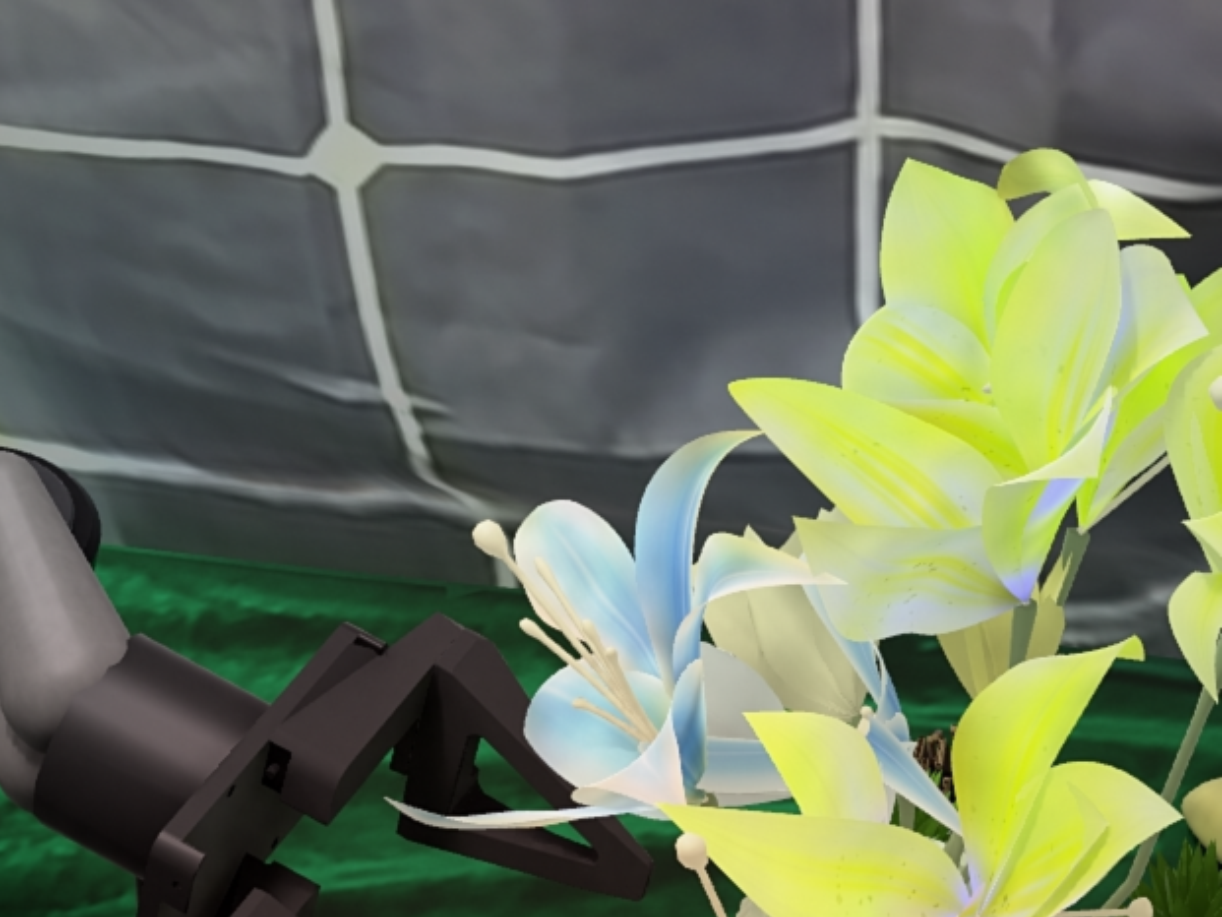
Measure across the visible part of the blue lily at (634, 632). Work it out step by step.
Real size ≈ 9.7 cm
Edge pixels: (572, 820), (700, 436)
Size in the image = √((700 − 572)² + (820 − 436)²) = 405 px
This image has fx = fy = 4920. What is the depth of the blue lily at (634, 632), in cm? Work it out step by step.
Distance = focal length × real size / size in the image = 4920 × 9.7 / 405 = 117.8 cm
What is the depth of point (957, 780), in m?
1.109
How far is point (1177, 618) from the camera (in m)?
1.059
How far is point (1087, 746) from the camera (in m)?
1.515
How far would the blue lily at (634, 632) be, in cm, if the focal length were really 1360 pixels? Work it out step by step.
Distance = focal length × real size / size in the image = 1360 × 9.7 / 405 = 32.6 cm
